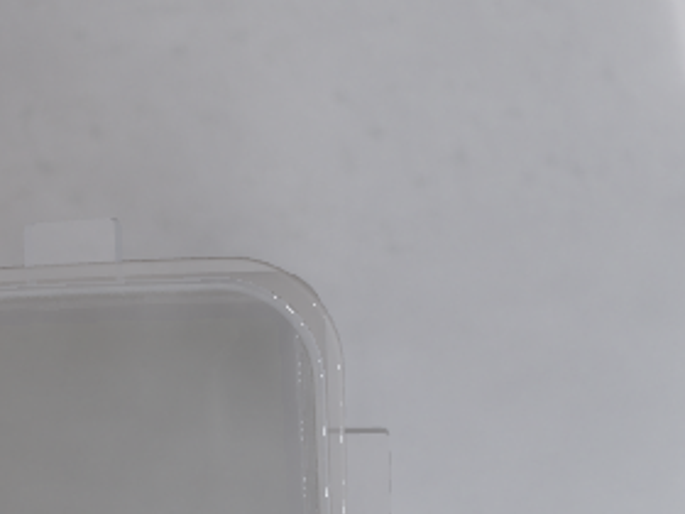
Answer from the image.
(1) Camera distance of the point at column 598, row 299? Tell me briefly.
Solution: Close to 21.0 cm.
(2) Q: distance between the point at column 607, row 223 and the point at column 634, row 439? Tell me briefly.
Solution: Straight line: 6.3 cm.
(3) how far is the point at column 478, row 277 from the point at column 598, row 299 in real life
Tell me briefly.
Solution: Roughly 3.5 cm.
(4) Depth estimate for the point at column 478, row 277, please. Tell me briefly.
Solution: Maybe 21.1 cm.
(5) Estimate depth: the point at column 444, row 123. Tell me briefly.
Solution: I'd estimate 20.9 cm.
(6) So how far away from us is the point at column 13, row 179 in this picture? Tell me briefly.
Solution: It's about 21.4 cm away.
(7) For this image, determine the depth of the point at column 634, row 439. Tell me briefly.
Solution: Somewhere near 21.1 cm.
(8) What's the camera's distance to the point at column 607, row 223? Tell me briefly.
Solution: Depth: 20.9 cm.
